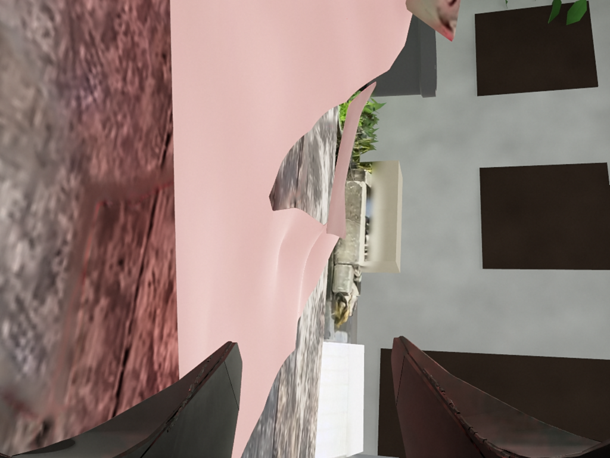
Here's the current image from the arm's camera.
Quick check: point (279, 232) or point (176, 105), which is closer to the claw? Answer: point (176, 105)
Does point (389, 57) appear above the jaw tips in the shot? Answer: yes
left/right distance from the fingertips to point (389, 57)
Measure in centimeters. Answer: right: 5.5cm
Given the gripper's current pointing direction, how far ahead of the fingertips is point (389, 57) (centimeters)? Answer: roughly 26.4cm
